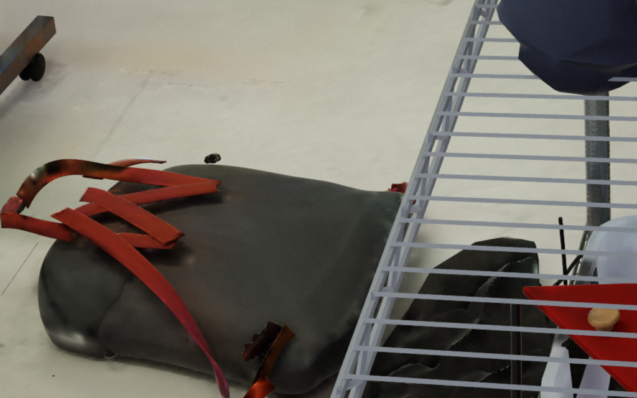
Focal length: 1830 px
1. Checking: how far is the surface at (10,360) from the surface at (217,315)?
0.26 metres.
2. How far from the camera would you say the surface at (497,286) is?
1.98 metres.
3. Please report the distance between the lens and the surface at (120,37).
2.66 metres.
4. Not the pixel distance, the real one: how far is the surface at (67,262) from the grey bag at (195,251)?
0.14 metres.
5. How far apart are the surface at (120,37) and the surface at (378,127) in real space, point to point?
0.48 metres.
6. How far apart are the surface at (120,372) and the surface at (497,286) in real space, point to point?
0.42 metres.
